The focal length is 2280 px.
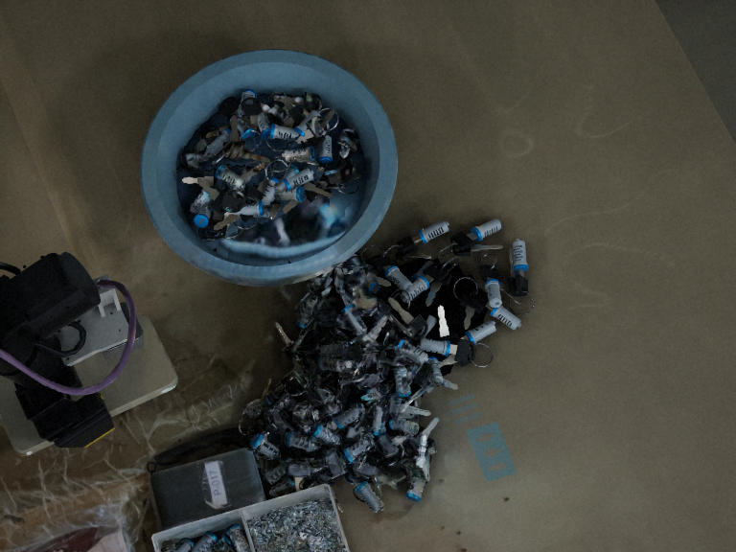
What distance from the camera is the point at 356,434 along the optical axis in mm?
2231

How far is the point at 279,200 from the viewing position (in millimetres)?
2288

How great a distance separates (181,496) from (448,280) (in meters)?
0.34

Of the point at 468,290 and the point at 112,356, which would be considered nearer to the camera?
the point at 112,356

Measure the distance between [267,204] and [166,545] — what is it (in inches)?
14.01

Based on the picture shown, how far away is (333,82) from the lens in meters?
2.32

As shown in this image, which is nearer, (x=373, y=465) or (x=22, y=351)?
(x=22, y=351)

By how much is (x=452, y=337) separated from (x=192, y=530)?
32.2 centimetres

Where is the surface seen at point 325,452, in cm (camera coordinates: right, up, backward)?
(-4.2, -17.3, -222.2)

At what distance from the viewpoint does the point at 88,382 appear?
221.8 cm

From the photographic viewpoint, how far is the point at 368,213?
2254 millimetres

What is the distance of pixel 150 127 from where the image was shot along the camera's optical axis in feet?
7.56

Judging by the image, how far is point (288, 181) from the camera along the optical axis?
2277 mm

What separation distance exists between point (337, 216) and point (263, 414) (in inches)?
8.45

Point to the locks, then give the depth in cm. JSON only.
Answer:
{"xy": [323, 143], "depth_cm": 230.2}

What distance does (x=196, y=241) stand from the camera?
2277mm

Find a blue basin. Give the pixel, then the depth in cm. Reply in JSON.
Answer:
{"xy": [354, 109], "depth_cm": 231.5}

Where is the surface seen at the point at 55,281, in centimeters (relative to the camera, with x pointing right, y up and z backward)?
(-27.7, -0.5, -201.3)
